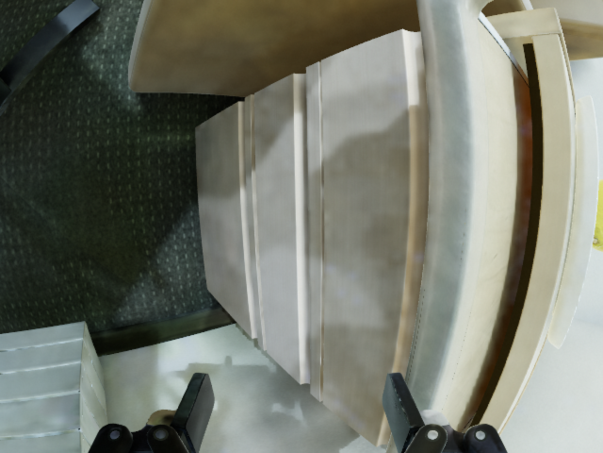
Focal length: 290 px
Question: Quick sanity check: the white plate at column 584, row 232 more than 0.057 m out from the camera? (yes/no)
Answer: Yes

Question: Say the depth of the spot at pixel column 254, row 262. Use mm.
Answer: That's 404 mm.

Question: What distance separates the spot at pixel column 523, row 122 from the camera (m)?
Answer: 0.152 m from the camera.

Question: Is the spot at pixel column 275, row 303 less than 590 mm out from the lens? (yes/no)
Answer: Yes

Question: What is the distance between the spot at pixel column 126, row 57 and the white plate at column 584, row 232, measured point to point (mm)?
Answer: About 833 mm apart.

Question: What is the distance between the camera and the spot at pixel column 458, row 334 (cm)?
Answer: 10.5 cm, roughly.

